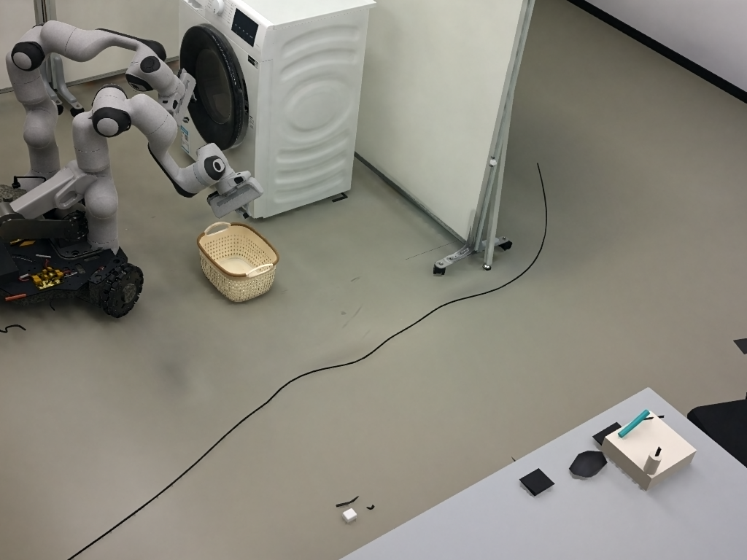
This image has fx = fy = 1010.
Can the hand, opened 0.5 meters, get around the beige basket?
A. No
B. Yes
B
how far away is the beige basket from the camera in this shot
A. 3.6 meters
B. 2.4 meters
A
